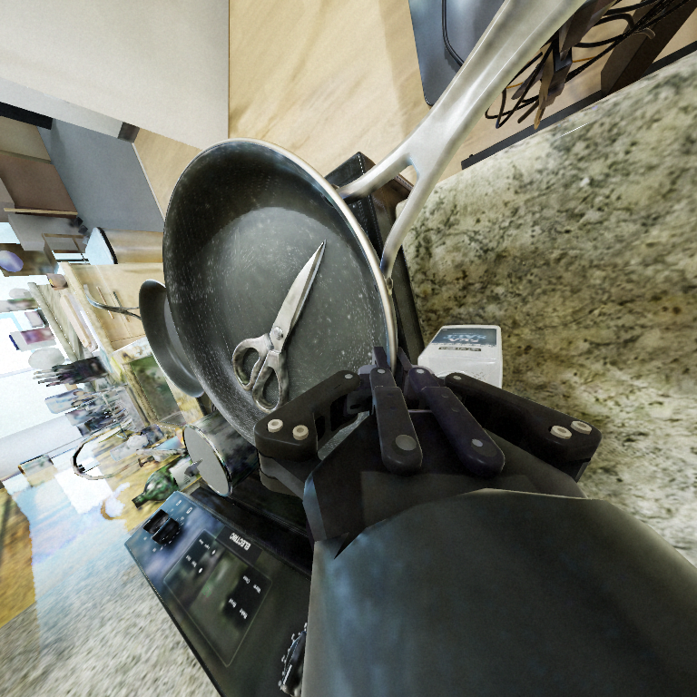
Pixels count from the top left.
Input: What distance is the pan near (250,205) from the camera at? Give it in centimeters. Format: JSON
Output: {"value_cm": 20.4}
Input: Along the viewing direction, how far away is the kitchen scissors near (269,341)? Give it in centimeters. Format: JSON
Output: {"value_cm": 24.1}
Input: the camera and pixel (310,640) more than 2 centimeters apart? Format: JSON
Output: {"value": true}
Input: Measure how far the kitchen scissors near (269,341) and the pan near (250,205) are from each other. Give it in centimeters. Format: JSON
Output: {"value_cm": 12.6}
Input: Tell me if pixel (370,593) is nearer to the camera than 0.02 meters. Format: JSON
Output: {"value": false}
